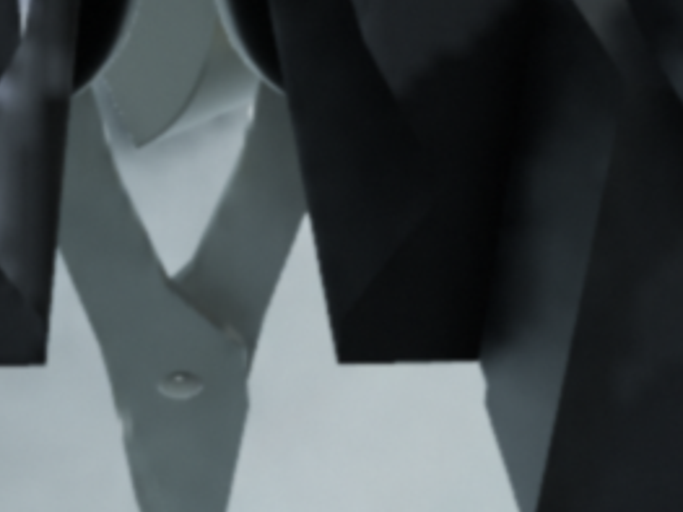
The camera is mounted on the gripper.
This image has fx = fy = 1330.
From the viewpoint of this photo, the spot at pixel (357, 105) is 7.9 cm away.
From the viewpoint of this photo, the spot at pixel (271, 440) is 34.5 cm away.
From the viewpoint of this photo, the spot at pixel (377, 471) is 36.2 cm away.
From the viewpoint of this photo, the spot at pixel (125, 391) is 17.0 cm away.
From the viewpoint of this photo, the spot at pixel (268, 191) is 14.5 cm away.
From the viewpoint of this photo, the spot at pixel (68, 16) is 9.5 cm away.
